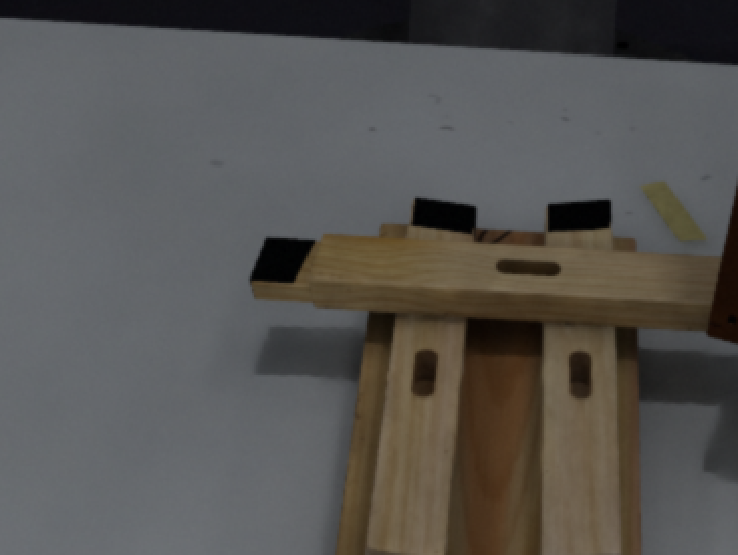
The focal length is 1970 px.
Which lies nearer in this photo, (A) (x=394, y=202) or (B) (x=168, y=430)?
(B) (x=168, y=430)

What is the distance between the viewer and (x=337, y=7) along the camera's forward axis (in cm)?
256.2

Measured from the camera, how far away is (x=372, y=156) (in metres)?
1.12

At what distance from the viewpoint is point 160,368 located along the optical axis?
0.99m

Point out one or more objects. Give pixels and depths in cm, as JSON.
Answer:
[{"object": "wooden leg", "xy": [404, 521], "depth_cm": 85.4}]

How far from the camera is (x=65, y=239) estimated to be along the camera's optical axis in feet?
3.50

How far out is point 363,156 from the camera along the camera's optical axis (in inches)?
44.05

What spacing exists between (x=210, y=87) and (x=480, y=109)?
0.528ft

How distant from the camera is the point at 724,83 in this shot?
46.05 inches

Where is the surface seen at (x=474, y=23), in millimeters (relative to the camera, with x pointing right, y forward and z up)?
(83, 1534, 198)

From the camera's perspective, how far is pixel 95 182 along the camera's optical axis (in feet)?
3.62

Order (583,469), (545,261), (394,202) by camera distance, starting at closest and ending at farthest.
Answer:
(583,469) → (545,261) → (394,202)

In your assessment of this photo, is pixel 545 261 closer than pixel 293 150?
Yes

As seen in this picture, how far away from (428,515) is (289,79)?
393 millimetres

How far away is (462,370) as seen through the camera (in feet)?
3.09

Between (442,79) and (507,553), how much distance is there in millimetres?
387

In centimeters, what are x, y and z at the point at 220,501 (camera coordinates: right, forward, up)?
(-6.9, 92.7, -10.4)

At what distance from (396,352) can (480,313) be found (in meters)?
0.05
